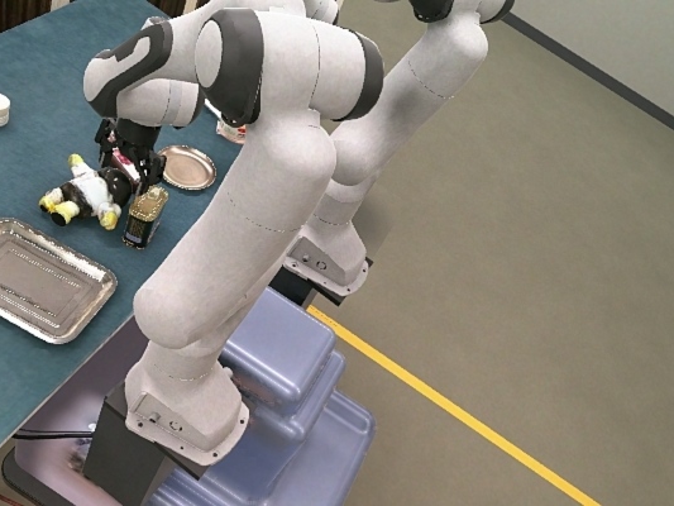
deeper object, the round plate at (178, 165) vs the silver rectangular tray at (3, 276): The round plate
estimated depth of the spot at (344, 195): 1324 millimetres
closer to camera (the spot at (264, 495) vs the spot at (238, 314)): The spot at (238, 314)
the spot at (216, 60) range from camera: 655 millimetres
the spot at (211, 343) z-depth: 971 millimetres
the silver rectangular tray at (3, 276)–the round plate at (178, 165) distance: 485 millimetres
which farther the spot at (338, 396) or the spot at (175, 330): The spot at (338, 396)
